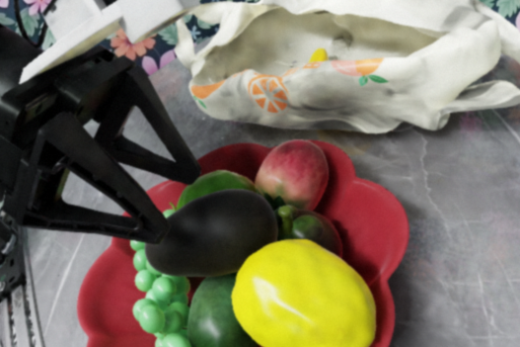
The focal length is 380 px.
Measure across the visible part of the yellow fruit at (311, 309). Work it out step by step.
Actual span ≈ 7.8 cm
Edges: (243, 264), (367, 346)
Span in the image = sqrt((367 - 243)^2 + (346 - 264)^2) = 149 px
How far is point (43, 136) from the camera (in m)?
0.139
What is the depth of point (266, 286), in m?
0.183
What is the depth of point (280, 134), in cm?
41.2
